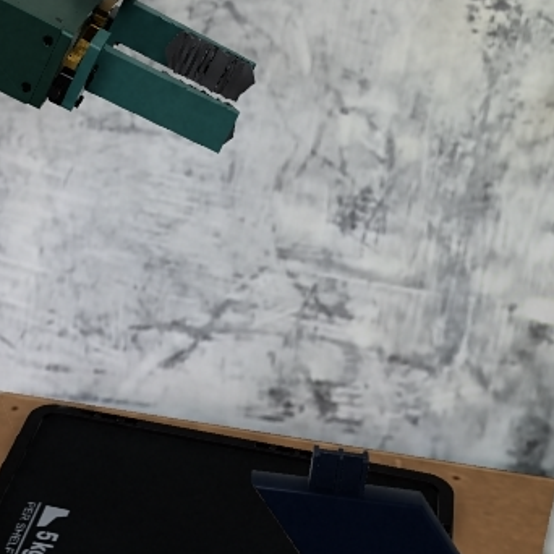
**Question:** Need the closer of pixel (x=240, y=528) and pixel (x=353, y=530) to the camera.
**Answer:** pixel (x=353, y=530)

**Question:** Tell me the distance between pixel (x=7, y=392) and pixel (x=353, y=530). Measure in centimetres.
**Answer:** ~64 cm

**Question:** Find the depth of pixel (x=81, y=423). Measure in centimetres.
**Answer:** ~93 cm

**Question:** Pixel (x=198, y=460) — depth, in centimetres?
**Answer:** ~91 cm

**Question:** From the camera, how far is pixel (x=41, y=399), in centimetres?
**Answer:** ~96 cm

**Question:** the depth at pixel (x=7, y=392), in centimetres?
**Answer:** ~96 cm

